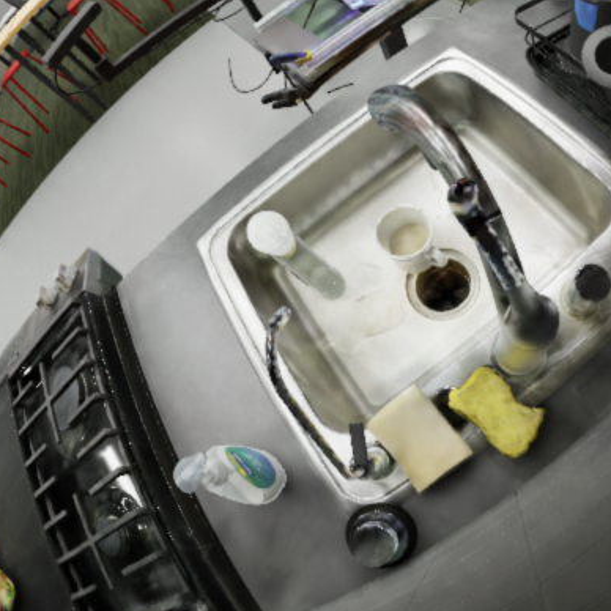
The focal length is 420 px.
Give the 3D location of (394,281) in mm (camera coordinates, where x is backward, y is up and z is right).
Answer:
(-657, 38, 140)

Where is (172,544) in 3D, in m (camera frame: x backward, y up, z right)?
(-0.462, -0.300, -0.174)

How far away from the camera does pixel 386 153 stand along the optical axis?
0.683m

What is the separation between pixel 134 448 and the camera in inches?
20.74

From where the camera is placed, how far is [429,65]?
57.8 cm

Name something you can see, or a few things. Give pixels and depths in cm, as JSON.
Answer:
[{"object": "cream rectangular cloth", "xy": [407, 438], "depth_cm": 43.2}, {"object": "sink stopper", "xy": [388, 531], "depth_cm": 40.1}]

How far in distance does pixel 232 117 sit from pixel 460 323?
1.870m

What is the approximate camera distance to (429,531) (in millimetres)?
420

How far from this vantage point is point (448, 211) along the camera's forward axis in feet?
2.118

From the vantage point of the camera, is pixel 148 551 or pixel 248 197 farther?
pixel 248 197

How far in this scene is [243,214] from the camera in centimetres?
64.8

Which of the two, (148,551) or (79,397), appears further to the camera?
(79,397)

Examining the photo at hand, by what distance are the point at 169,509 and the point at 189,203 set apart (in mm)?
1705

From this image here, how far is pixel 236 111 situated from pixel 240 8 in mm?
968

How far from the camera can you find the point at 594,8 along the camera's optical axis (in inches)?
12.50

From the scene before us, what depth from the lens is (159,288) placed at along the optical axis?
0.688 m

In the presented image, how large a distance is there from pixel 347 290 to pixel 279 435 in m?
0.266
